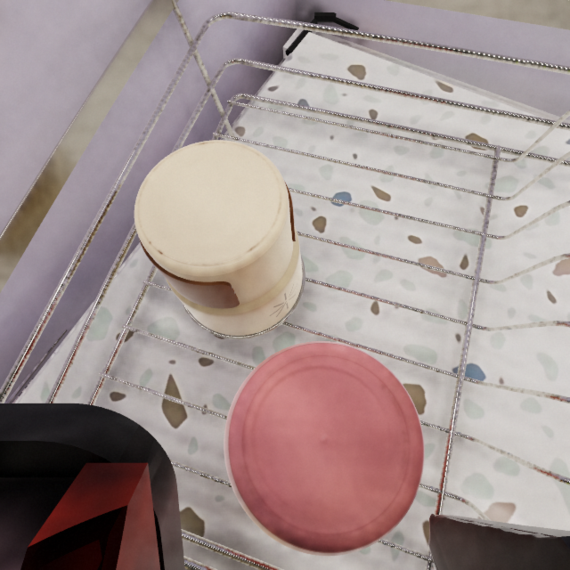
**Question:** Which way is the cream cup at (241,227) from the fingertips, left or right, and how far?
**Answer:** 19 millimeters left

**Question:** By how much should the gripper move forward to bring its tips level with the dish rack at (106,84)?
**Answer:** roughly 106 millimeters

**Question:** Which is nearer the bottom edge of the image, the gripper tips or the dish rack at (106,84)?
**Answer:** the gripper tips

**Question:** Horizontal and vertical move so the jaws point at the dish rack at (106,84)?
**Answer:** 87 millimeters left, 142 millimeters up

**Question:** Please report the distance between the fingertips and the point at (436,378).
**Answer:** roughly 150 millimeters

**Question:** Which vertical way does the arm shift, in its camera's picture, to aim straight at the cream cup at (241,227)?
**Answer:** up

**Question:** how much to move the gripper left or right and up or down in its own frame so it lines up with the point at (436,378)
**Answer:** 92 millimeters right, 20 millimeters down

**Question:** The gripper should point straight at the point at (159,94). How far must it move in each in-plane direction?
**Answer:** 90 millimeters left, 156 millimeters up

